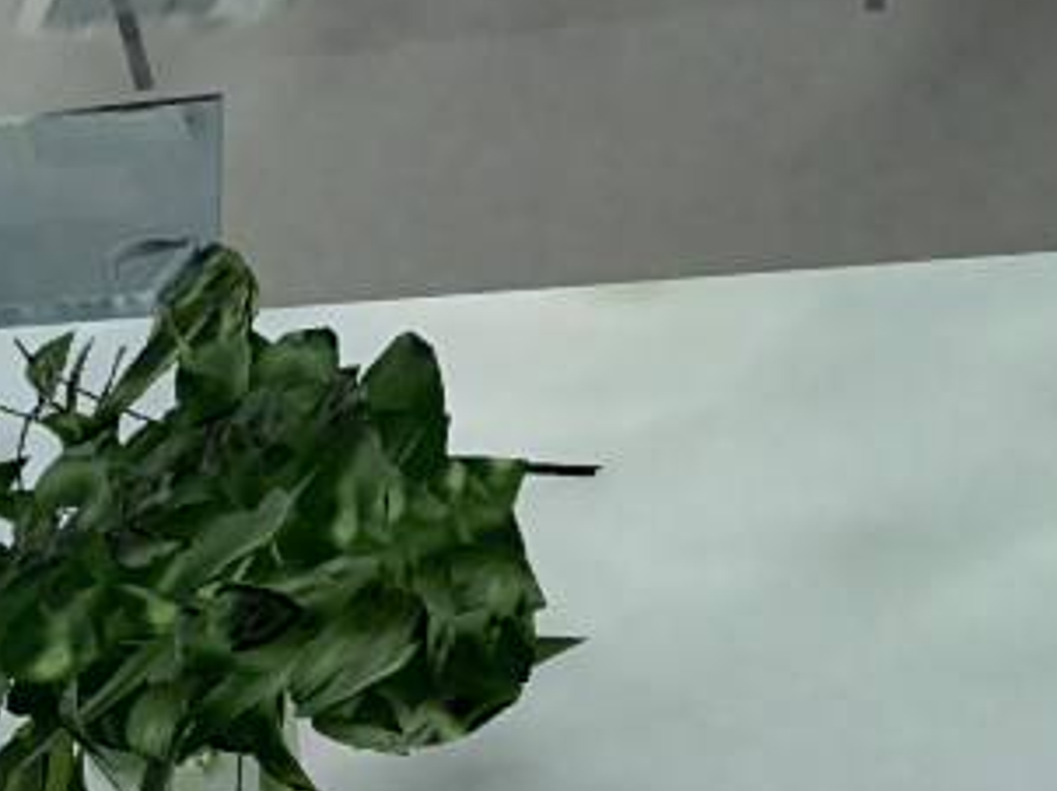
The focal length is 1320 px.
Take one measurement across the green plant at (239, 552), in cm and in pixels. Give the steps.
Actual span ≈ 25.6 cm
Edges: (22, 717), (443, 399)
Span in pixels = √((443 - 22)² + (717 - 399)²) = 528 px
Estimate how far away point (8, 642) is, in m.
0.555
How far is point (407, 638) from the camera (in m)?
0.551
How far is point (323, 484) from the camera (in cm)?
59.6
